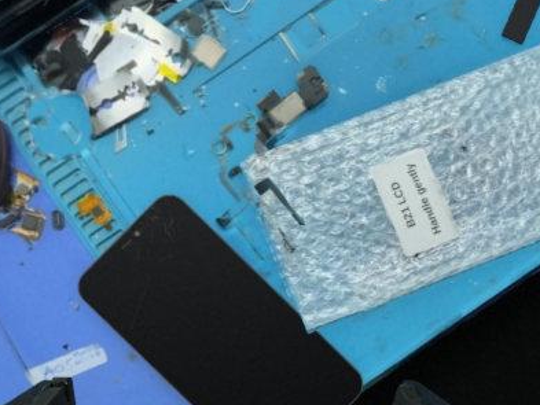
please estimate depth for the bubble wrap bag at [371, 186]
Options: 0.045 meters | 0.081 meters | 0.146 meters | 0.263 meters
0.263 meters

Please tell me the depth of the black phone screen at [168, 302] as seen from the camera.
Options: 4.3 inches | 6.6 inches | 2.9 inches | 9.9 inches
9.9 inches

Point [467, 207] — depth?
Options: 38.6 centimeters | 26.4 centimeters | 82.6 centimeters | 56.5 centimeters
26.4 centimeters

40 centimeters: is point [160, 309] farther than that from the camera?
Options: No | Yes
No

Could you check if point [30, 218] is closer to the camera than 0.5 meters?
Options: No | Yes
Yes

